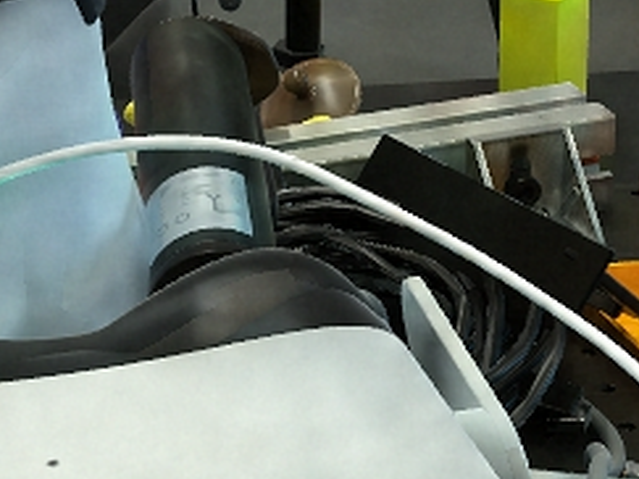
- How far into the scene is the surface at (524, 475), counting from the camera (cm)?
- 41.8 cm
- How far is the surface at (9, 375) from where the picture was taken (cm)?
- 40.7 cm
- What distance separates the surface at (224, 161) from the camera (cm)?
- 65.8 cm
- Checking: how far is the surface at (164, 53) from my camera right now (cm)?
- 73.0 cm
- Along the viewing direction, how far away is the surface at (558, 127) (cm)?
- 76.9 cm
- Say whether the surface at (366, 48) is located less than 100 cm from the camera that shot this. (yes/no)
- no
